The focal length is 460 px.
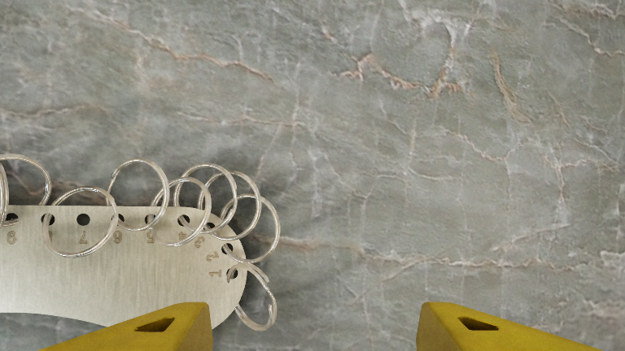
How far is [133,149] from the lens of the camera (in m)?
0.15

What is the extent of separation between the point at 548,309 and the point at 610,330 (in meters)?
0.03

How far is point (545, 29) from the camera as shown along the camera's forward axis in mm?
184

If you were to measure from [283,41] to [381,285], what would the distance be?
0.10 m

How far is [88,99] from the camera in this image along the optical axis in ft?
0.48

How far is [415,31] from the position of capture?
0.564ft

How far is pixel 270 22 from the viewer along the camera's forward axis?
16.0cm

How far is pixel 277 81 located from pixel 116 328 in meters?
0.10

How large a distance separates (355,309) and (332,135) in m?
0.06

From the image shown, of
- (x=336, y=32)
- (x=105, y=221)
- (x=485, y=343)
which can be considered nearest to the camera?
(x=485, y=343)

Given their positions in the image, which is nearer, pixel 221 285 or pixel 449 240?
pixel 221 285

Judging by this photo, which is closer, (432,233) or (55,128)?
(55,128)

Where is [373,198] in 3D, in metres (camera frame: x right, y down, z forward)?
(0.022, 0.009, 0.170)

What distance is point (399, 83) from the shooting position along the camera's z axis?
171mm

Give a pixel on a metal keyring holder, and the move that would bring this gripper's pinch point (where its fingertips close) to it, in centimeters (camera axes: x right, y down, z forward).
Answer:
(191, 262), offset (-4.0, -0.1, 5.8)

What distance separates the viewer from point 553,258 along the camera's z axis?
0.615ft

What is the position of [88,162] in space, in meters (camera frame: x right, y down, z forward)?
(-0.072, -0.004, 0.148)

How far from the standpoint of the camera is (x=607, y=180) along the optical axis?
0.19 metres
